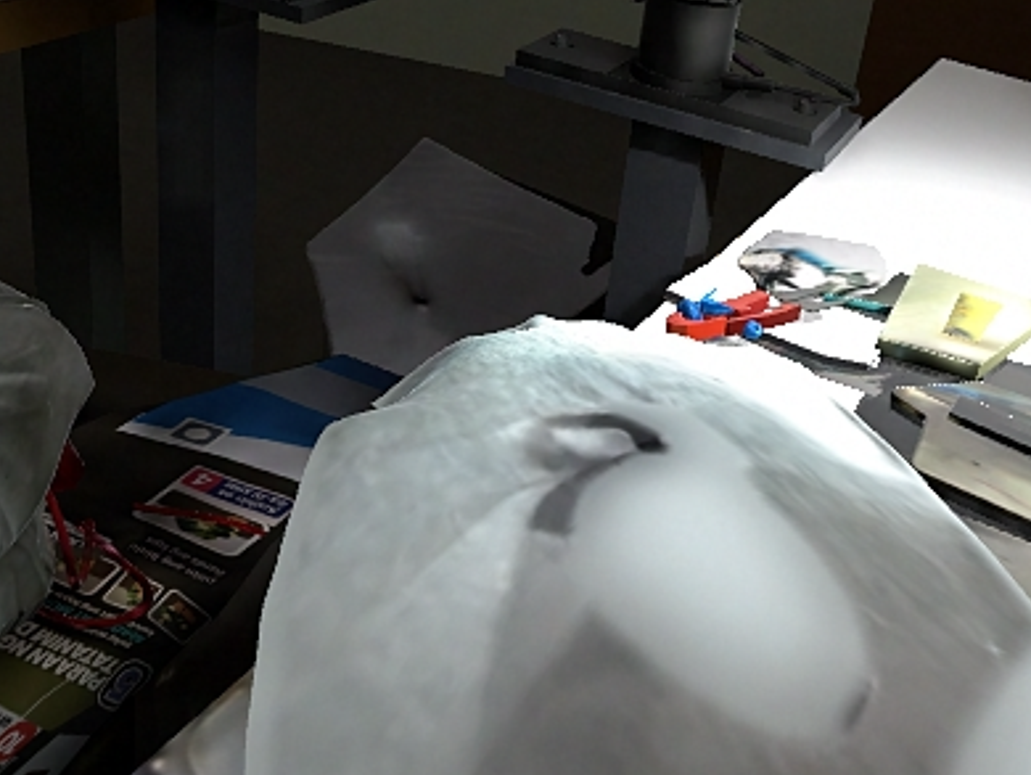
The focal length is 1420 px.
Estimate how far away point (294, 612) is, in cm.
45.3
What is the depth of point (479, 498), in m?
0.487
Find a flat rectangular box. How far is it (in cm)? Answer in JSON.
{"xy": [913, 345], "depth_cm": 69.3}
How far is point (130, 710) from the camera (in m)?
0.809
